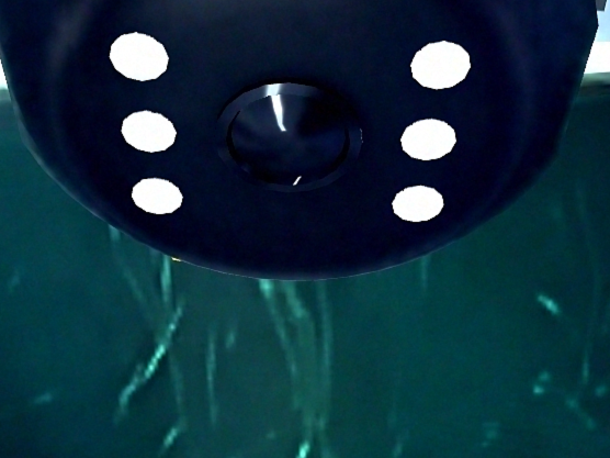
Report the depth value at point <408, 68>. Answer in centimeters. Approximately 10.9 cm.
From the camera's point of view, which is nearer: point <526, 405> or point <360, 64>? Point <360, 64>.
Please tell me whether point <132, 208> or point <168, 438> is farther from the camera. Point <168, 438>.
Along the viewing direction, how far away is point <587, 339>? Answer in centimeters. Approximately 30.4 cm.
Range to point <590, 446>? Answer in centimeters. Approximately 31.2 cm.
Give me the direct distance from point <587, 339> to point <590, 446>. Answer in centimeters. Approximately 3.6 cm.
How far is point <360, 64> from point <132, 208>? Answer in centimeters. Approximately 3.8 cm.
